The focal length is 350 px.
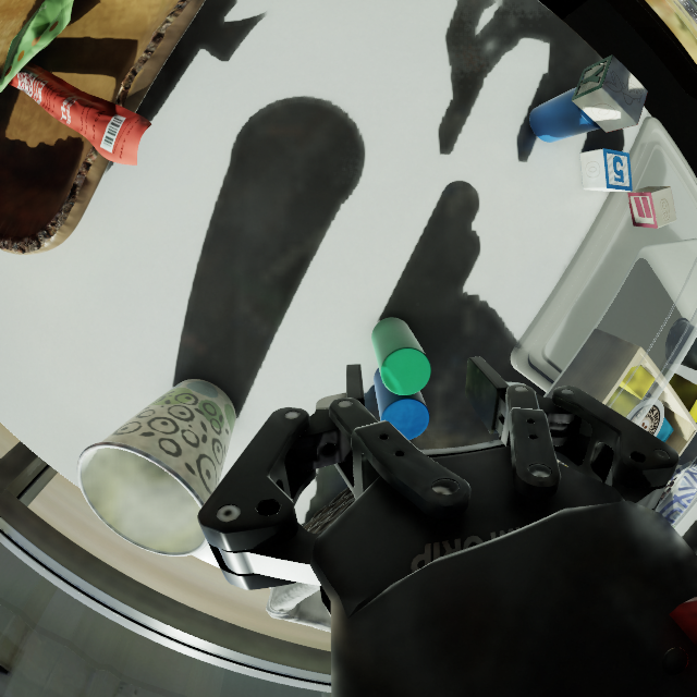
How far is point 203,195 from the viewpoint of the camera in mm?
210

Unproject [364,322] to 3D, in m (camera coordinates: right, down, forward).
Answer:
(0.011, -0.018, 0.244)

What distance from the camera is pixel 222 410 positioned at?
24.1 centimetres

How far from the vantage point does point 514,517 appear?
0.068 meters

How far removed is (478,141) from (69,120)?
0.278m

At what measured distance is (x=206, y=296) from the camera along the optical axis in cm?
23.5

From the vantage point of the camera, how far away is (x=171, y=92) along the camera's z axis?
0.181 m

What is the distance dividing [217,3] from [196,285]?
22.5 centimetres

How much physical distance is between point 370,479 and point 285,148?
204 mm

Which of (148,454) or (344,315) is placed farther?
(344,315)

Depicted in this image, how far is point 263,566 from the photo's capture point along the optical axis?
0.072m

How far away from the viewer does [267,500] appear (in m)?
0.078

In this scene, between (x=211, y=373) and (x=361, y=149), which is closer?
(x=361, y=149)

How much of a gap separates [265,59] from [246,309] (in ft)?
0.597

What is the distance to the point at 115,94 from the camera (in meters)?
0.149

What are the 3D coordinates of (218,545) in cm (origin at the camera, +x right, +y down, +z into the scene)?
(-3.1, 4.7, 7.1)
